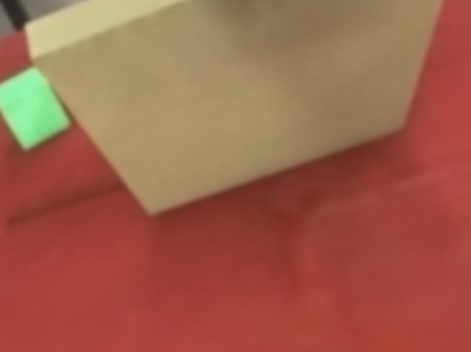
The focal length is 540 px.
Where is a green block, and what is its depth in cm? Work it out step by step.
Position in the image: (32, 110)
Edge pixels: (14, 78), (46, 137)
Span in pixels = √((46 − 14)² + (137 − 78)²) = 67 px
Real span ≈ 7.5 cm
Distance from the camera = focal length × real span ÷ span in pixels = 540 × 7.5 ÷ 67 = 60.4 cm
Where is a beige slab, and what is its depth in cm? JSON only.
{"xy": [285, 62], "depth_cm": 29.2}
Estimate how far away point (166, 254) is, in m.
0.397
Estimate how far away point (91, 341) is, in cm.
36.0
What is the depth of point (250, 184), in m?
0.425
